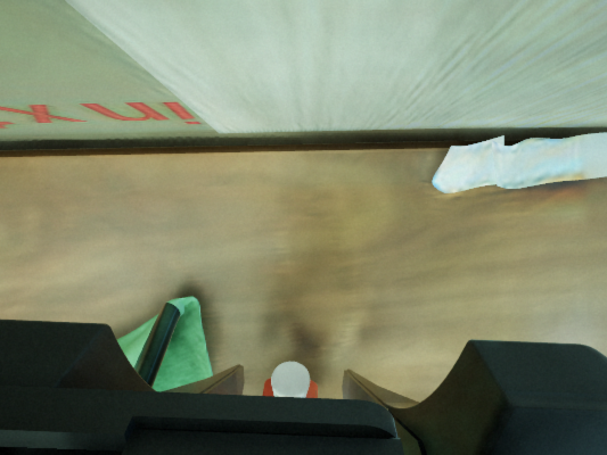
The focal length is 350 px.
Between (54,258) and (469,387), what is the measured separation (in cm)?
18.2

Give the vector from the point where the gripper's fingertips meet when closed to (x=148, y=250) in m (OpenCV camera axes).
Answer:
(-0.068, -0.055, 0.008)

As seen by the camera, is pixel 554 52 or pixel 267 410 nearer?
pixel 267 410

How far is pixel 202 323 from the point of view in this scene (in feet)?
0.560

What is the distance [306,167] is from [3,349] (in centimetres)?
12.3

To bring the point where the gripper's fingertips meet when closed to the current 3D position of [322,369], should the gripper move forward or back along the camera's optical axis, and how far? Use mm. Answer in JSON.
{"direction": "forward", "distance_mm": 20}

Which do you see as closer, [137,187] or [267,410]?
[267,410]

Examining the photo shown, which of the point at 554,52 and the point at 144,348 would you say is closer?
the point at 554,52

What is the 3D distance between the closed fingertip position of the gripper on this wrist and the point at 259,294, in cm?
4.0

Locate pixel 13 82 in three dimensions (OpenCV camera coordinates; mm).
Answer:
(-72, -36, 87)

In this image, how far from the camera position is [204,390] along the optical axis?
100 millimetres

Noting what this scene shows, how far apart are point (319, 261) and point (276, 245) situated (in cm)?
2.2

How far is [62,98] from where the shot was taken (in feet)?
0.330

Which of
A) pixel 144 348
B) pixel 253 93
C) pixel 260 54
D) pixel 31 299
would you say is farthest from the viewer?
pixel 31 299

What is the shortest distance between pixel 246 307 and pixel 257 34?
0.131m

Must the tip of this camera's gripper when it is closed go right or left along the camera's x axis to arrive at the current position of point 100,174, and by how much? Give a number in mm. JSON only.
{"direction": "left", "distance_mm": 86}

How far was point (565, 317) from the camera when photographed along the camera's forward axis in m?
0.167

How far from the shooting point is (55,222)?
6.33 inches

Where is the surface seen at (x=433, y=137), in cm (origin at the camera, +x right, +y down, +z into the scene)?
(6.5, -4.5, 17.4)

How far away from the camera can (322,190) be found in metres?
0.156

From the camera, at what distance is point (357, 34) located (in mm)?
61

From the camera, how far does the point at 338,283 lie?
0.165m

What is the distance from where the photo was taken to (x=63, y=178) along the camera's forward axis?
0.514 feet

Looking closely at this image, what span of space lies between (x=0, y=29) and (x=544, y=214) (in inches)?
7.48

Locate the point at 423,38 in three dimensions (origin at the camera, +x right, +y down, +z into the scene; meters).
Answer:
(0.022, -0.034, 0.063)

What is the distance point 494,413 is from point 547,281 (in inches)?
5.87

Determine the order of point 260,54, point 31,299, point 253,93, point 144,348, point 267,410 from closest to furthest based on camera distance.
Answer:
point 267,410, point 260,54, point 253,93, point 144,348, point 31,299
